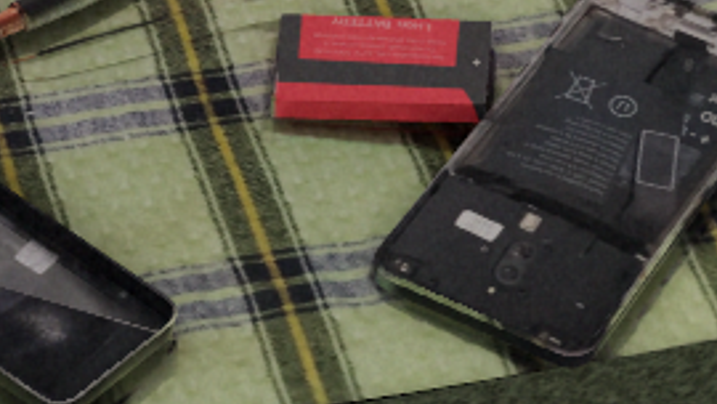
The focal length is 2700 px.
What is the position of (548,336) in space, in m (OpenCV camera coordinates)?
(0.057, 0.040, 0.809)

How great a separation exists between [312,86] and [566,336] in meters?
0.127

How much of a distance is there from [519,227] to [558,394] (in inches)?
2.15

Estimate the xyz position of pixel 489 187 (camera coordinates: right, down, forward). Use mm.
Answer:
(41, -5, 849)

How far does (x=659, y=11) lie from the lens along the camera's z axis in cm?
91.3

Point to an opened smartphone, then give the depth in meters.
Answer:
(519, 269), 0.826 meters

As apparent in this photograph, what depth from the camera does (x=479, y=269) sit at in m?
0.826

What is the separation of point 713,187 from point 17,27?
0.234 metres

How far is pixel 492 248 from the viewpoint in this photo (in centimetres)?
83.2

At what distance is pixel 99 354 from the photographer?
799 millimetres

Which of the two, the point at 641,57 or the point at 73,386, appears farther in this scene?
the point at 641,57

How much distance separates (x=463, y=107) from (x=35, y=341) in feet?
0.533

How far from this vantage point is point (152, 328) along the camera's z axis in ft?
2.647

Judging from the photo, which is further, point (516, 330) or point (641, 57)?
point (641, 57)

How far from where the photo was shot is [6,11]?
0.890 m

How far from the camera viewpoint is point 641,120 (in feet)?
2.860

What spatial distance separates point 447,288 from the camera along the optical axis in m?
0.821

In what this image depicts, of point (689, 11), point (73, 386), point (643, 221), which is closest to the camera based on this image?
point (73, 386)
